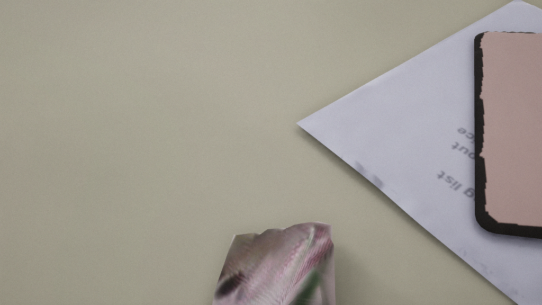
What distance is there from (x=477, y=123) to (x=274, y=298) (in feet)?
0.553

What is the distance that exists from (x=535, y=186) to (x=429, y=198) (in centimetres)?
5.1

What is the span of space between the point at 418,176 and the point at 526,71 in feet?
0.360

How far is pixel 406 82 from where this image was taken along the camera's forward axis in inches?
11.83

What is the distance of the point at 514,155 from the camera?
0.806 feet

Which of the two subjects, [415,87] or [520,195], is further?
[415,87]

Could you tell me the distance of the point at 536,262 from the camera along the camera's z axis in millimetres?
212

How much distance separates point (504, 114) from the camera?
0.267 meters

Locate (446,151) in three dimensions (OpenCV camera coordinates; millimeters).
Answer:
(97, -1, 259)

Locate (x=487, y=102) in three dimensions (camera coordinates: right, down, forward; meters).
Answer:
(0.126, -0.029, 0.275)

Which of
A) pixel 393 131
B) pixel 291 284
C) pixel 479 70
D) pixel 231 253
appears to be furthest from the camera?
pixel 479 70

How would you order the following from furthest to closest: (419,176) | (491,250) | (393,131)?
(393,131), (419,176), (491,250)

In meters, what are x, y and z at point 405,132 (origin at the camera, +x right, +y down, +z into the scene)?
(0.077, -0.011, 0.270)

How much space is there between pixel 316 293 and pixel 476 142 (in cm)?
15.0

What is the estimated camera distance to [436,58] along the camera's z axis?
12.47 inches

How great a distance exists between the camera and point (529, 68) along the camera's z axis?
0.293 m

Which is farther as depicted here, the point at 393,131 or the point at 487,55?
the point at 487,55

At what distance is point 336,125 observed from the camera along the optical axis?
0.907ft

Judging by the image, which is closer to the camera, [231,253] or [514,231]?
[231,253]

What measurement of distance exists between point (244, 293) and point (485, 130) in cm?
16.7

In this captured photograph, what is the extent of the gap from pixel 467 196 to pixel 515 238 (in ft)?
0.095

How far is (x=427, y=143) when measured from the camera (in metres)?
0.263

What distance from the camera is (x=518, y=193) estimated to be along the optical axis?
0.753 ft
